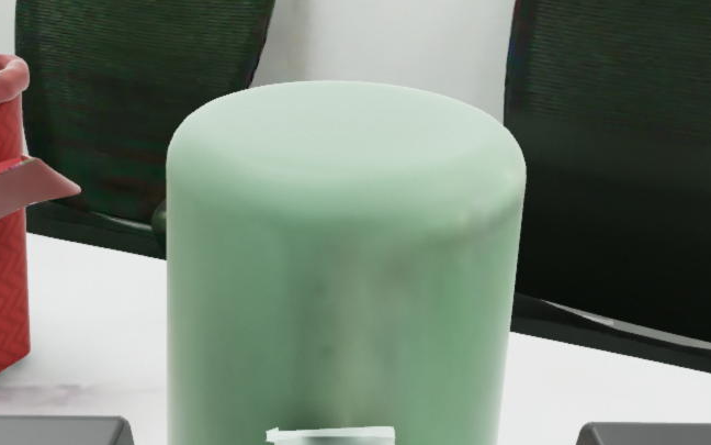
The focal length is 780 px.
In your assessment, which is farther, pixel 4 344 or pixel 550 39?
pixel 550 39

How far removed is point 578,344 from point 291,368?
96.4cm

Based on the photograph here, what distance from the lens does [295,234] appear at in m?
0.141

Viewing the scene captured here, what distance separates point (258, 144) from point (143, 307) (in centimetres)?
38.3

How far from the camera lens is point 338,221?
0.140 m

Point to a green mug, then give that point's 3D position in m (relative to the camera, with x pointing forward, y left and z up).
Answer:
(401, 255), at (0.143, -0.008, -0.006)

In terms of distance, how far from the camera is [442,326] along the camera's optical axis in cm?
15.4

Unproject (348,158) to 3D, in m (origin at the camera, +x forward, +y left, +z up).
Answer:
(0.149, 0.001, 0.012)

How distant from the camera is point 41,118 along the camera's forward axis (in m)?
1.206

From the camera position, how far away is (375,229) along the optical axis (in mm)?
140

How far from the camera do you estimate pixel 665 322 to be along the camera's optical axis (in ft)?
3.431

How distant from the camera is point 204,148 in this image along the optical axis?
0.505 ft

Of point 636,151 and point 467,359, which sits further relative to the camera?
point 636,151

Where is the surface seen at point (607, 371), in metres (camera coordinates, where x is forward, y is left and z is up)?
(0.474, -0.152, -0.090)

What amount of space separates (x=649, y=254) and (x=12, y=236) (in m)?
0.812

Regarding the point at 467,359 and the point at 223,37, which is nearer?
the point at 467,359

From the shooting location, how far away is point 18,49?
1204mm

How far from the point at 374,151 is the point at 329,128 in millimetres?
16
